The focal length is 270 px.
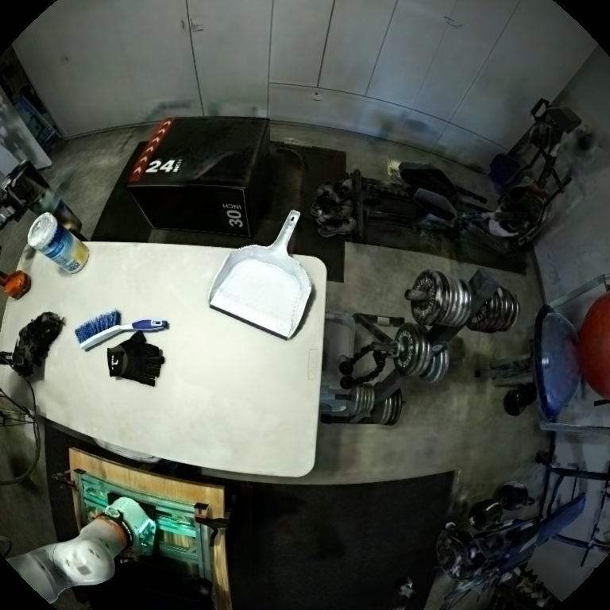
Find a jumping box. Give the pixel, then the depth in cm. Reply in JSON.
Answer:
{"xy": [216, 175], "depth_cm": 124.3}

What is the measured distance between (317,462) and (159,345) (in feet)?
3.840

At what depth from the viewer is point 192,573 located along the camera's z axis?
1.782 ft

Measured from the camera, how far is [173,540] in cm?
58.2

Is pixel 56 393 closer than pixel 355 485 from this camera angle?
Yes

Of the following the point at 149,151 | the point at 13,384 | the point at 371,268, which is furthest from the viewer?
the point at 371,268

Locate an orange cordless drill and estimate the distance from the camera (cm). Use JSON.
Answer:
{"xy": [16, 279], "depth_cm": 55.5}

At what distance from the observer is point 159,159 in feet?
4.108

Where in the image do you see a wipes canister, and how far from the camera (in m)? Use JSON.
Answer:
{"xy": [70, 249], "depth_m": 0.583}

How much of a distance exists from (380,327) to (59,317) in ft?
5.342

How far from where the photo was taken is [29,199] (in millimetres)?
493

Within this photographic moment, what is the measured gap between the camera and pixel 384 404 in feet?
3.603

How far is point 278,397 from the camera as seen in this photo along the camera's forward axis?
0.646 meters

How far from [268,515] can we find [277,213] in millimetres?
1932

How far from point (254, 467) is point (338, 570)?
4.785 ft

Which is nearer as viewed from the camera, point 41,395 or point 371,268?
point 41,395

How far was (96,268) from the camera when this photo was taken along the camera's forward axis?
2.218ft

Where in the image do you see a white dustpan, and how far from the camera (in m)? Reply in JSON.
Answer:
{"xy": [247, 273], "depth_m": 0.724}

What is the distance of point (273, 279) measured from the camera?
728 millimetres

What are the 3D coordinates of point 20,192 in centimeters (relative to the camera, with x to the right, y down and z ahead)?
(-87.9, -34.7, 44.6)

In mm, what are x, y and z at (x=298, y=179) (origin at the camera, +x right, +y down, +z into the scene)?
(-51, -954, 1902)
